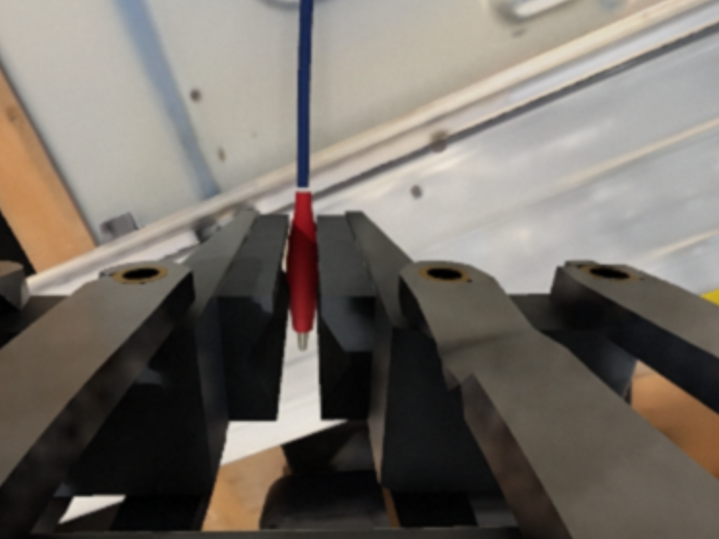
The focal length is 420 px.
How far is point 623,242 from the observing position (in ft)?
0.446

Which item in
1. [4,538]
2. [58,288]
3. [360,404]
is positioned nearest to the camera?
[4,538]

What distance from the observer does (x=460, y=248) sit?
0.133m

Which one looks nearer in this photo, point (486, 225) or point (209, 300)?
point (209, 300)

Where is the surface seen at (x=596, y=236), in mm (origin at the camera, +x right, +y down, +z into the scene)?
(70, -9, 135)

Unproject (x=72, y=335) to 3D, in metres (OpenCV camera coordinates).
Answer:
(-0.023, 0.005, 0.032)

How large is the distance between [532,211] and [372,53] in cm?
6.6

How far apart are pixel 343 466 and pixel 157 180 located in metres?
0.156

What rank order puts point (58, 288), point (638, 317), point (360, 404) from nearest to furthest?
1. point (638, 317)
2. point (360, 404)
3. point (58, 288)

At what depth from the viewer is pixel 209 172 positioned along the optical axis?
130 millimetres

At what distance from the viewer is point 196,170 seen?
0.127m

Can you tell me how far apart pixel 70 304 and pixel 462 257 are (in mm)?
112

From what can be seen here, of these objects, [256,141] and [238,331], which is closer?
[238,331]

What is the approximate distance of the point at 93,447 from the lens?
0.046 metres

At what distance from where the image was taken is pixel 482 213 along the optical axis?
132 millimetres

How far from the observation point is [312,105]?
0.424 feet

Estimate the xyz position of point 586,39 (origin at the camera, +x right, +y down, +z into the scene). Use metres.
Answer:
(0.059, -0.060, 0.124)

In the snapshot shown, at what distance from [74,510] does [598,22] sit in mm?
231

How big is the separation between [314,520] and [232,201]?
0.452 ft

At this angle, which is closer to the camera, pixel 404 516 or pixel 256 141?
pixel 404 516

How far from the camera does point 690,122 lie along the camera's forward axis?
132 millimetres

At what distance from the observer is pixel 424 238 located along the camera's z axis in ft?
0.432
